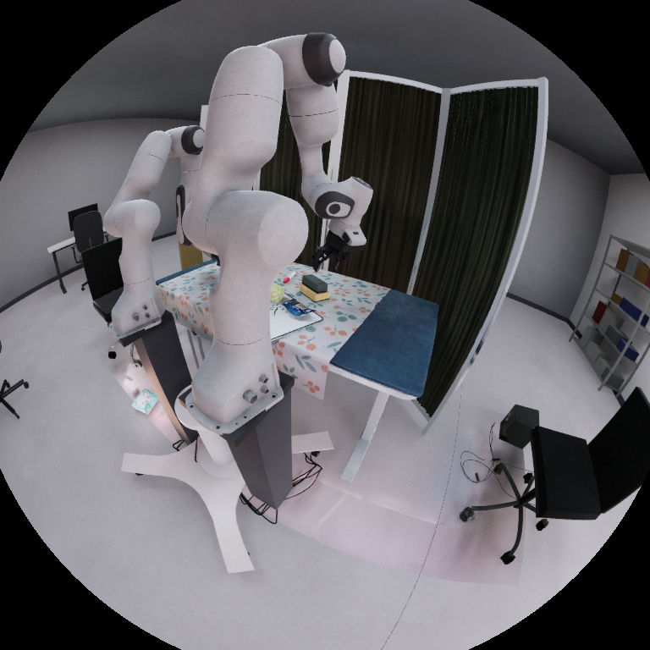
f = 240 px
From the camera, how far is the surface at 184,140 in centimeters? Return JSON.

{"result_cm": 52.4}

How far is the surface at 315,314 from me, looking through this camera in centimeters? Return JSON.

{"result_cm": 81.5}

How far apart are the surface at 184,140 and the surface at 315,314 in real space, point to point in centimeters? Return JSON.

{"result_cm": 73.8}

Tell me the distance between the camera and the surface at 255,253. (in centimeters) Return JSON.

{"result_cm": 27.9}

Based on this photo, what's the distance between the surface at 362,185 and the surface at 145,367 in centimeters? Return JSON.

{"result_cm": 99.3}

